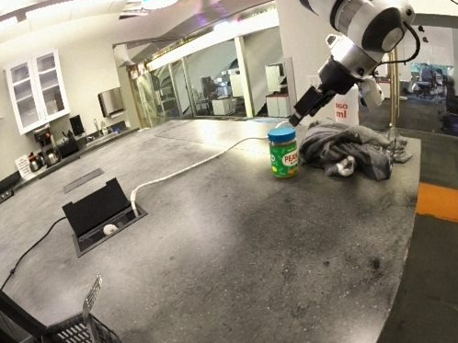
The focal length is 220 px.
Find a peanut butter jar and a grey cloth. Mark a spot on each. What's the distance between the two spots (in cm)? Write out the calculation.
Peanut butter jar: at (287, 150), depth ≈ 54.8 cm
Grey cloth: at (337, 138), depth ≈ 54.2 cm
Difference in the image plane ≈ 13.6 cm
Depth difference = 54.8 − 54.2 = 0.6 cm
Total distance = √(difference in the image plane² + depth difference²) = √(13.6² + 0.6²) = 13.6 cm
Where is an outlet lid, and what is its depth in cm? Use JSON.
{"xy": [109, 201], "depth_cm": 55.2}
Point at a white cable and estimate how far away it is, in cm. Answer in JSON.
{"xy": [132, 194], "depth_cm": 57.3}
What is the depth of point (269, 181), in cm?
59.4
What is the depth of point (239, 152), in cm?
82.8
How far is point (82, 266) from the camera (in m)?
0.353
